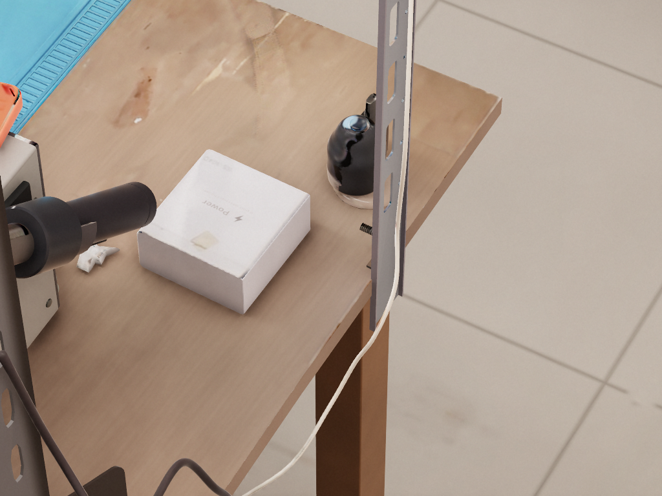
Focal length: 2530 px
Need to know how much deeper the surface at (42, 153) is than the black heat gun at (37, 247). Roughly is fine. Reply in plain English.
It's 0.3 meters farther away.
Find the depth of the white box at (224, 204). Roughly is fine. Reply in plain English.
1.7 meters, roughly.
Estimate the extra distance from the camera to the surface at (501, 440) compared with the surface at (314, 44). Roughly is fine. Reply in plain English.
It's 0.7 meters deeper.
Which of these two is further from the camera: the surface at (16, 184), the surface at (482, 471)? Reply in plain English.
the surface at (482, 471)
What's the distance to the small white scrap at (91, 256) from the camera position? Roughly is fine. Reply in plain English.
Roughly 1.7 meters from the viewpoint.
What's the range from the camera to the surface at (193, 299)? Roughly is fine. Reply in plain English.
Maybe 1.7 meters.
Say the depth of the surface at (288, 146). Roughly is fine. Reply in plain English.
1.8 meters, roughly.
